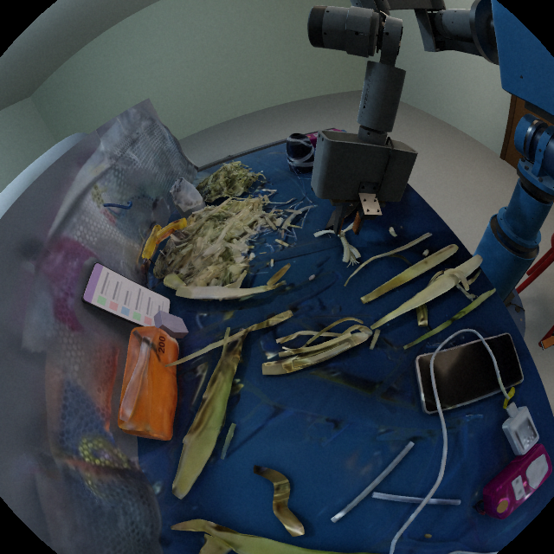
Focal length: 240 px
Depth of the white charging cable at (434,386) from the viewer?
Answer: 9 inches.
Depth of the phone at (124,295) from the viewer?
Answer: 14 inches.
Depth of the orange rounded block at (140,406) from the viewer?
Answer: 10 inches.
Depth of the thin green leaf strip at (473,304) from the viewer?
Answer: 11 inches.
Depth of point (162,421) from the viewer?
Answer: 10 inches.
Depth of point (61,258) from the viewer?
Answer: 10 inches.
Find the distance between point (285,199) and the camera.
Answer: 21 inches.
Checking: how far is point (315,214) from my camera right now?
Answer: 19 inches.
